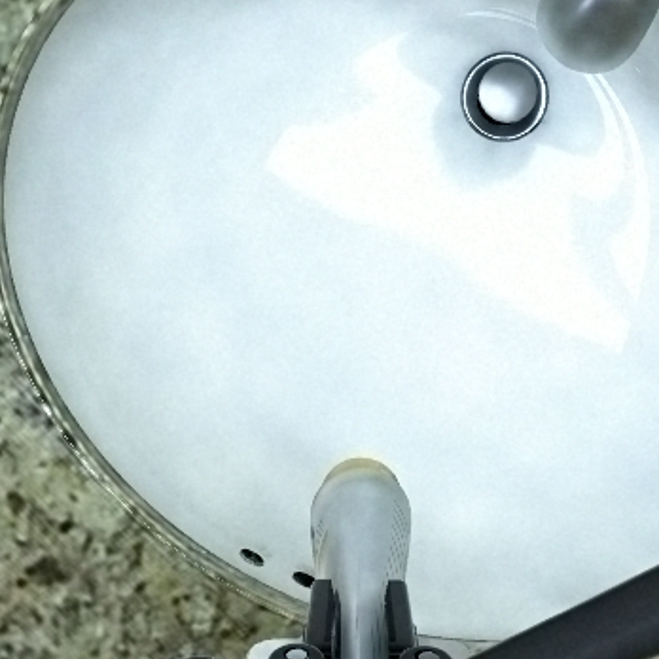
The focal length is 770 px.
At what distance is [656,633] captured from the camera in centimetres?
4.8

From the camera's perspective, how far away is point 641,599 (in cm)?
4.9

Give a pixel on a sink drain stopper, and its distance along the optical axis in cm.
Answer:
[504,97], 47.9 cm

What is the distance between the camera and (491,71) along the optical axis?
47.9 cm

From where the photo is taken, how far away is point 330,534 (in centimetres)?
22.3

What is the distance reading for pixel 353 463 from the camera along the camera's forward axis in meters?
0.301

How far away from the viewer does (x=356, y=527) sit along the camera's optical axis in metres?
0.205

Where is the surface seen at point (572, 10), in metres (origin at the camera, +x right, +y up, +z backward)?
(0.086, 0.112, -0.266)

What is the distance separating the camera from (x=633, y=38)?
26.9cm

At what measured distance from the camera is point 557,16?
10.66 inches
